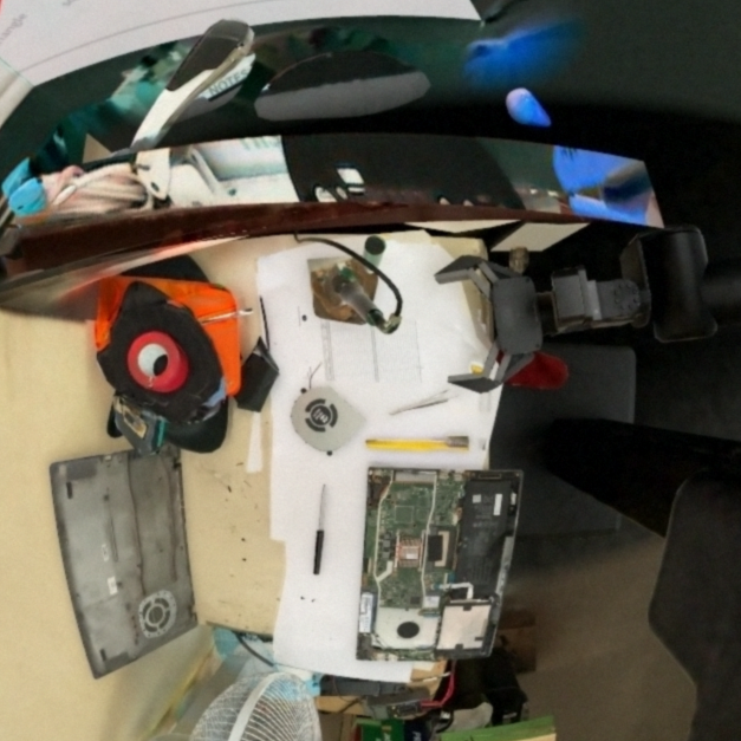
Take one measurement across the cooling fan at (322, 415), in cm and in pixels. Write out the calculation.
True size ≈ 9.6 cm
Endpoints: (302, 388), (344, 444)
Apparent size = √((344 − 302)² + (444 − 388)²) = 70 px
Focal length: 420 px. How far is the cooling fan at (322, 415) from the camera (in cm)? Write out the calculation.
Depth = focal length × true size ÷ apparent size = 420 × 9.6 ÷ 70 = 57.6 cm
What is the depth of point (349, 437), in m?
0.558
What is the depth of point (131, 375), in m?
0.470
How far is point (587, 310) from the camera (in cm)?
29.0
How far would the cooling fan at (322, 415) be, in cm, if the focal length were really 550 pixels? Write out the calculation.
Depth = focal length × true size ÷ apparent size = 550 × 9.6 ÷ 70 = 75.4 cm
